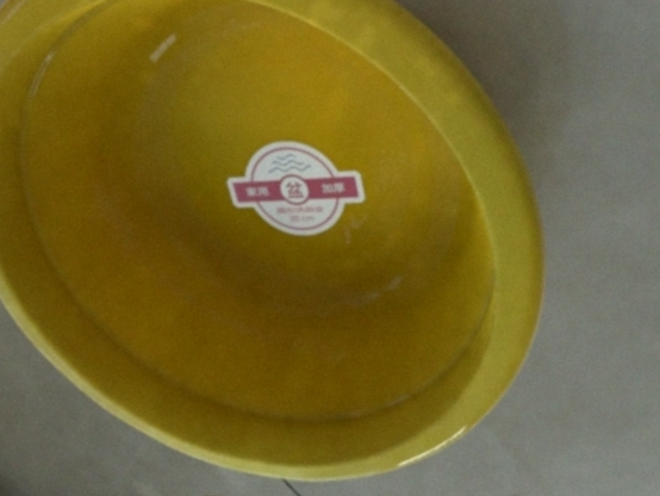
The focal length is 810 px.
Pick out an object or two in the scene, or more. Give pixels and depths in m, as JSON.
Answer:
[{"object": "yellow basin", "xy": [269, 265], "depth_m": 0.535}]

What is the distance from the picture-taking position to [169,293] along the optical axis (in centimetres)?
52.1

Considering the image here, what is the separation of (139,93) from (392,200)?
16.2 centimetres

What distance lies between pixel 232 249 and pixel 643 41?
0.903 ft

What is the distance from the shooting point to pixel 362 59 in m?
0.44

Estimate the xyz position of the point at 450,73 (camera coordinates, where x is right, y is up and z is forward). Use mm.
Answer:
(46, 67, 313)

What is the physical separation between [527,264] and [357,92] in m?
0.16

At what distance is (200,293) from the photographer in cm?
53.2

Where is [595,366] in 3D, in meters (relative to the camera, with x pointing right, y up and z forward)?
(0.166, -0.074, 0.508)

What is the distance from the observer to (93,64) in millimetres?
434

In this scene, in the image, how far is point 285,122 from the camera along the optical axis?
47.4 centimetres

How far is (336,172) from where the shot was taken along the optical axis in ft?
1.58

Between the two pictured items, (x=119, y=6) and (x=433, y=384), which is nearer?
(x=119, y=6)

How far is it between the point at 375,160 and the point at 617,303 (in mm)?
166

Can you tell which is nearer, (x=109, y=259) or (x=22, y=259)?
(x=22, y=259)

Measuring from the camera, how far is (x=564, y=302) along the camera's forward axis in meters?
0.49

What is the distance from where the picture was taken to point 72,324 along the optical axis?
0.47 meters

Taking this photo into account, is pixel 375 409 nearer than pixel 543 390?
Yes
